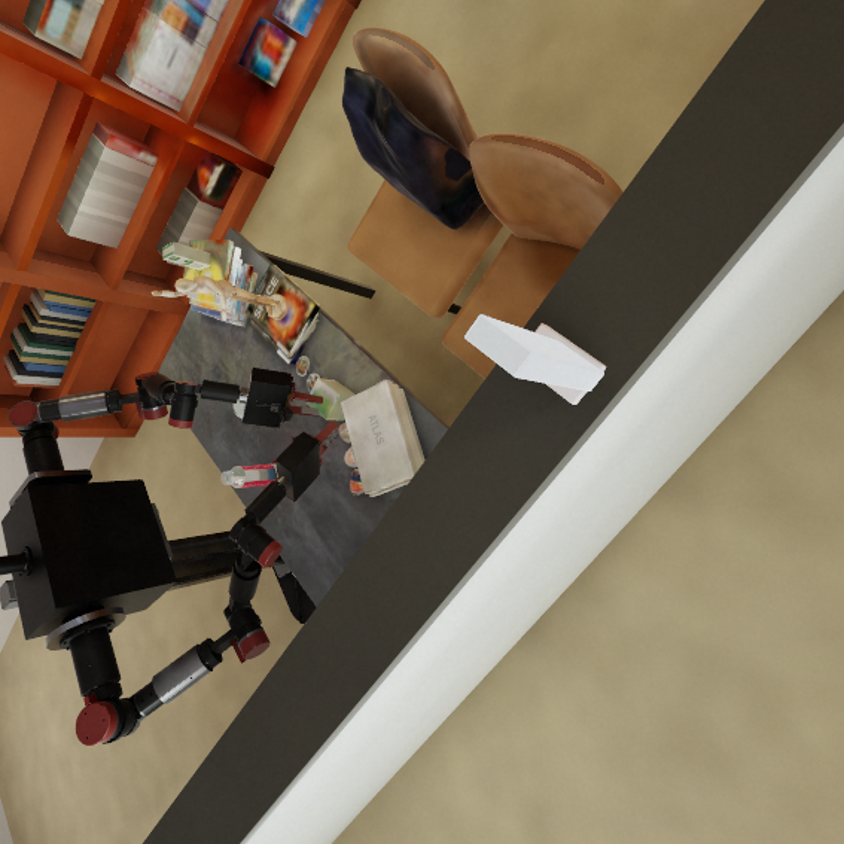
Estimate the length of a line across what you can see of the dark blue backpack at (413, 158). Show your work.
Real size ≈ 46.5 cm
Edges: (342, 94), (474, 213)
Size in pixels = √((474 − 342)² + (213 − 94)²) = 178 px
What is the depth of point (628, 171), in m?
1.86
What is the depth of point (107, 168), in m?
2.50
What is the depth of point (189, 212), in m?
2.88
